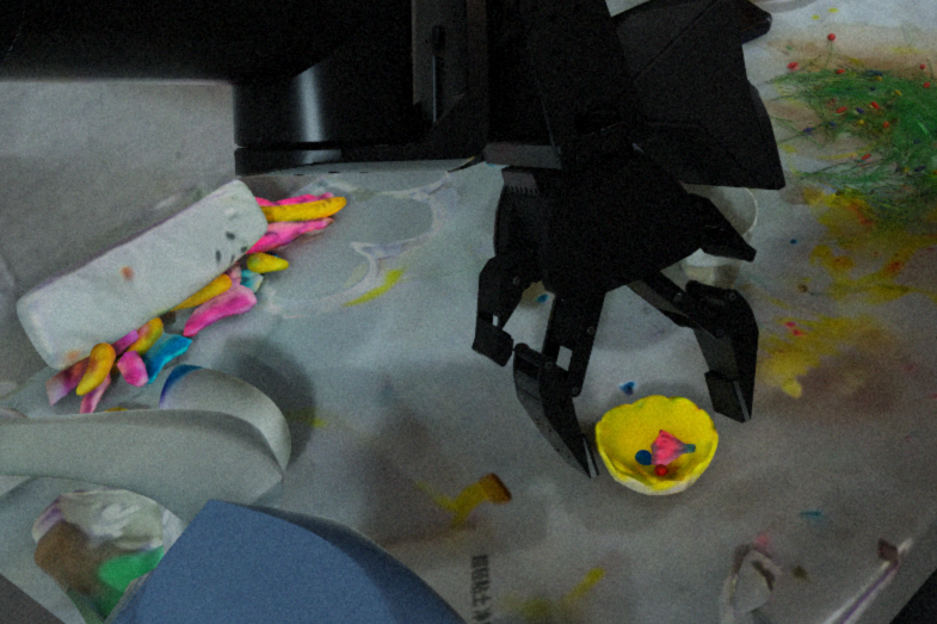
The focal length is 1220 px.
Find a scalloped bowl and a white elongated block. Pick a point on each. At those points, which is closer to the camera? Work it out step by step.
Scalloped bowl: pixel (647, 421), depth ≈ 60.7 cm
White elongated block: pixel (137, 288), depth ≈ 70.4 cm
Depths: 60.7 < 70.4
Answer: scalloped bowl
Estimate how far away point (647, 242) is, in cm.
52.3
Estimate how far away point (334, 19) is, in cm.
46.6
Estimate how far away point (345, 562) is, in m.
0.43
